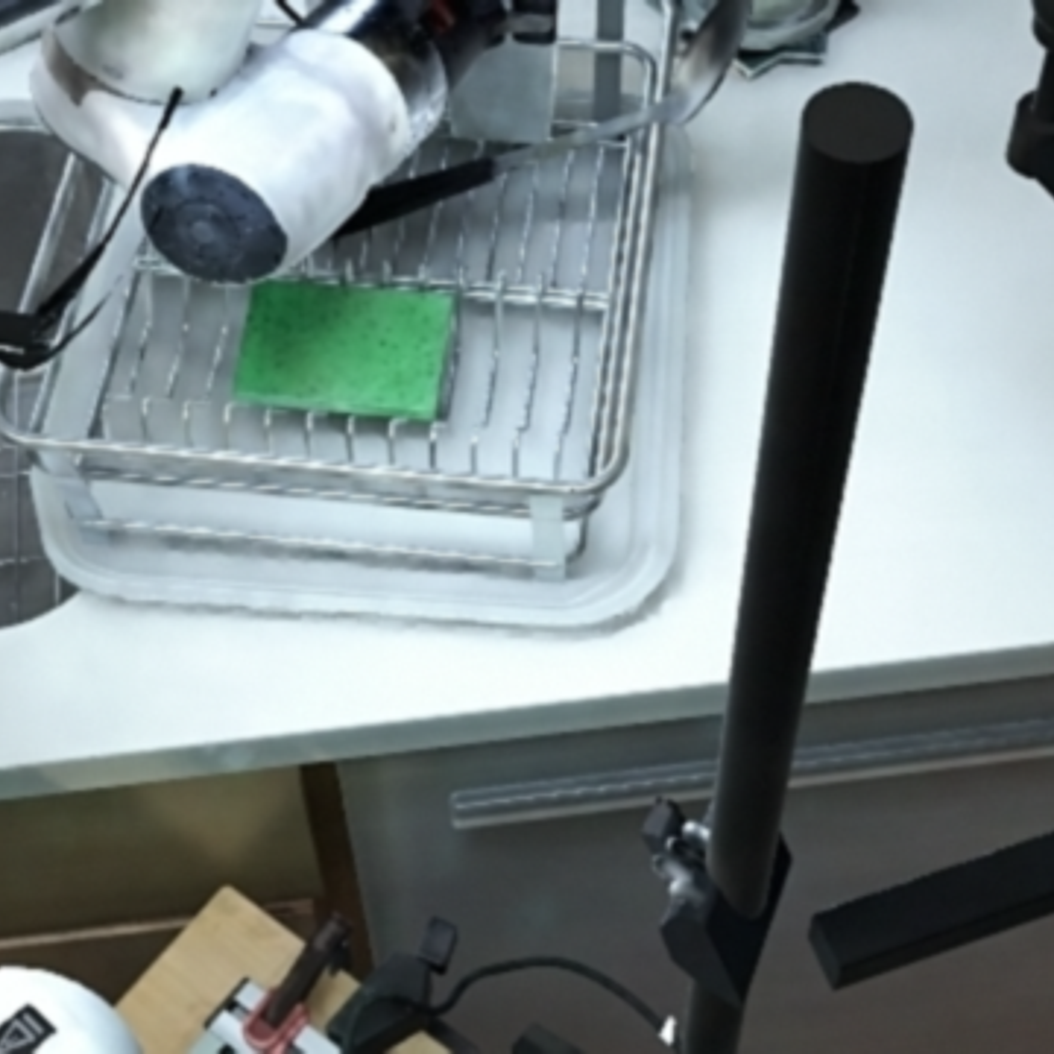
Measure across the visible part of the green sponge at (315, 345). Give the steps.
Real size ≈ 11.8 cm
Endpoints: (241, 339), (444, 358)
Size in the image = √((444 - 241)² + (358 - 339)²) = 204 px
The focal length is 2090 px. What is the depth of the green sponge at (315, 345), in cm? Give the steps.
Distance = focal length × real size / size in the image = 2090 × 11.8 / 204 = 120.9 cm
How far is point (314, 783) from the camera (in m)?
1.271
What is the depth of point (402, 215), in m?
1.267
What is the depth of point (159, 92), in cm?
100.1
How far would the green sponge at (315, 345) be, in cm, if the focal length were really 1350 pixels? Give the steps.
Distance = focal length × real size / size in the image = 1350 × 11.8 / 204 = 78.1 cm
